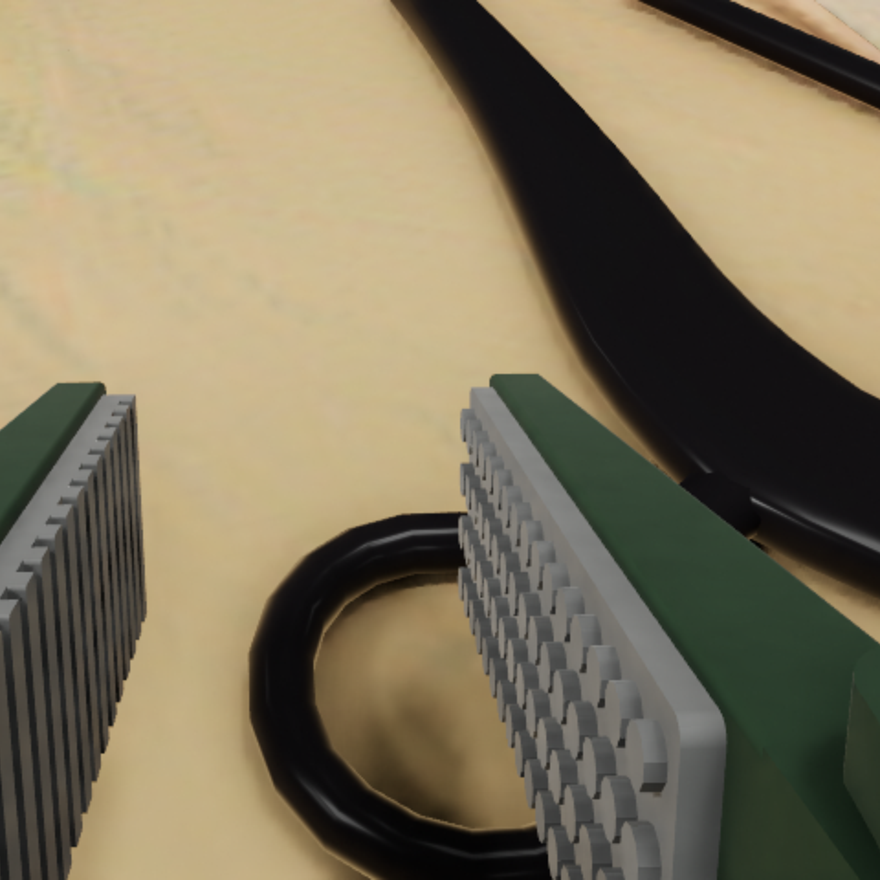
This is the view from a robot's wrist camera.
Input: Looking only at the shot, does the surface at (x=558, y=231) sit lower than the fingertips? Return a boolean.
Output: False.
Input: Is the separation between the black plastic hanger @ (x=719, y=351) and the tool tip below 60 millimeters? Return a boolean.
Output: False
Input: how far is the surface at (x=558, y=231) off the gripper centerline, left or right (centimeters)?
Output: 4.1 centimeters right.
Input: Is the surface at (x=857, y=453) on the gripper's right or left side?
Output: Right.
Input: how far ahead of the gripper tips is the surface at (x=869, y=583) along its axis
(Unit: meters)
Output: 0.030 meters.
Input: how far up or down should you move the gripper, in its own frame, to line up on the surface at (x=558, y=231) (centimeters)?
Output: 1.7 centimeters up.
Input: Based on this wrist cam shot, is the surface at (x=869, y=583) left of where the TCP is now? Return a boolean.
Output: False
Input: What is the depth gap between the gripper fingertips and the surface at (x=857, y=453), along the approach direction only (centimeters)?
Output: 4.3 centimeters.
